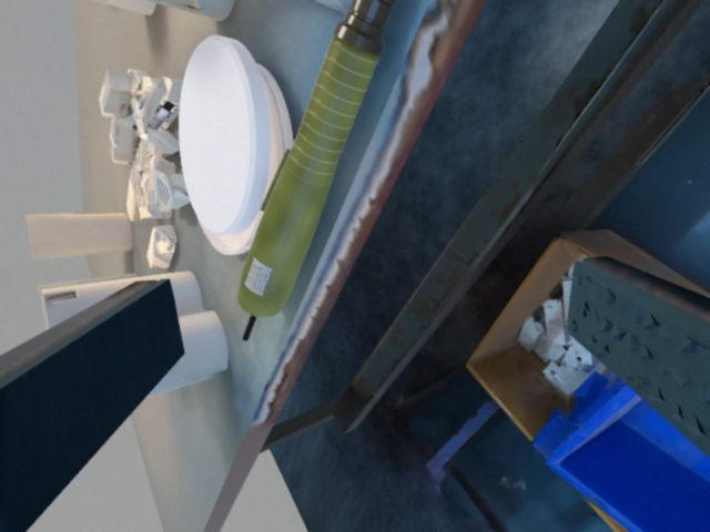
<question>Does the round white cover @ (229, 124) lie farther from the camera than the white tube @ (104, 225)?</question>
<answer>no</answer>
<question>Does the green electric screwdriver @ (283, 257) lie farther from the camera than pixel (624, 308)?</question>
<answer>yes</answer>
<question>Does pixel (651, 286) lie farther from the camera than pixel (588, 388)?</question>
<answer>no</answer>
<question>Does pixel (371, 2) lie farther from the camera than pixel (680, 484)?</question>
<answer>no</answer>
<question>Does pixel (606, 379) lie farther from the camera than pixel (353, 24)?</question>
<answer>yes</answer>
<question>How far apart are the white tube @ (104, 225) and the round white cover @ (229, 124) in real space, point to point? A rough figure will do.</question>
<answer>65 centimetres</answer>
